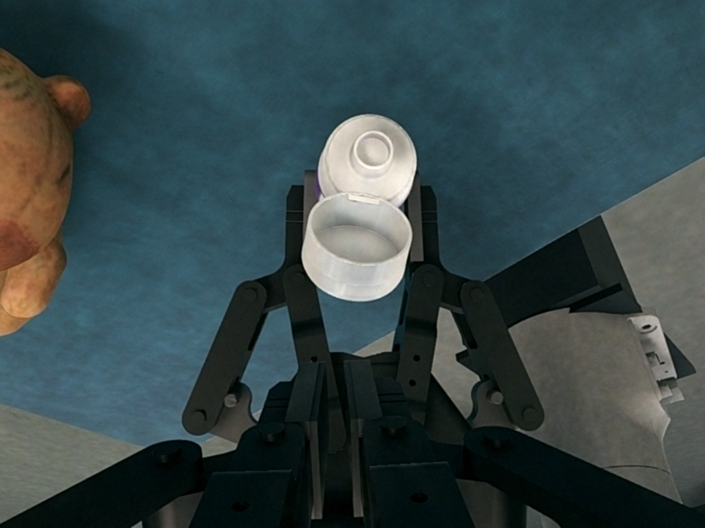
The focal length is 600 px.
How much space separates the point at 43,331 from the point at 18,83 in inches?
14.05

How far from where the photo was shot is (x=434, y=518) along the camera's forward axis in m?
0.08

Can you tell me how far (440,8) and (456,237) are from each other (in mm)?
187

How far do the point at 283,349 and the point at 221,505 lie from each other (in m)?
0.50

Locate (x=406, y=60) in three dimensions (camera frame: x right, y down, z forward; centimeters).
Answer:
(3.1, -11.6, 34.1)

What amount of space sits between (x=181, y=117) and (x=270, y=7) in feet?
0.30

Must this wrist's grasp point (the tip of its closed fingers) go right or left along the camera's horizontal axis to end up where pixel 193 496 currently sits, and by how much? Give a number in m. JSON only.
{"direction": "left", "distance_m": 0.023}

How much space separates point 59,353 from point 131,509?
537mm

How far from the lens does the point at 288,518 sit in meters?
0.09

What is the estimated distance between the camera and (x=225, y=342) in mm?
219

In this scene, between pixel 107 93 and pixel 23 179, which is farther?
pixel 107 93

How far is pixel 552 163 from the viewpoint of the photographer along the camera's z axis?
40.5 cm

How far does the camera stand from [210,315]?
53.0 cm

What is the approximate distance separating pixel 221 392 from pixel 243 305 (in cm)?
3.3

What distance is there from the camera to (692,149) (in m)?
0.40

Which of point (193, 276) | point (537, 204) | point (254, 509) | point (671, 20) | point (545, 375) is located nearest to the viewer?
point (254, 509)

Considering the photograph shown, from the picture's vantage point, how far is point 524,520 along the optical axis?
0.351ft

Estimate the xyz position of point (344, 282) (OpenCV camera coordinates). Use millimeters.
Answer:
(-2, 5, 169)

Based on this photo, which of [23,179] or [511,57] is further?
[511,57]

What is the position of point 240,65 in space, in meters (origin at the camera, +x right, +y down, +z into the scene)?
(-0.064, -0.113, 0.340)

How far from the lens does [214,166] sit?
0.40m

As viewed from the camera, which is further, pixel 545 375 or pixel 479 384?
pixel 545 375

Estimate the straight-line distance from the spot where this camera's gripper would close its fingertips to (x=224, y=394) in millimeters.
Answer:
78

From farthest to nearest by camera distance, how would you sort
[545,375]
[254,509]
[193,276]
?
[545,375], [193,276], [254,509]

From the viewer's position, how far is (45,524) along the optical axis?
0.09 meters

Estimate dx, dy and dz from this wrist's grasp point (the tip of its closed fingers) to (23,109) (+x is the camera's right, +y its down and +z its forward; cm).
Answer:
(-12.8, -9.8, 8.7)

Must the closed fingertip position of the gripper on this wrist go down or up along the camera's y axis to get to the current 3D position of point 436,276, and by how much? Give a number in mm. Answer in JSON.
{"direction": "up", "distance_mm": 32}
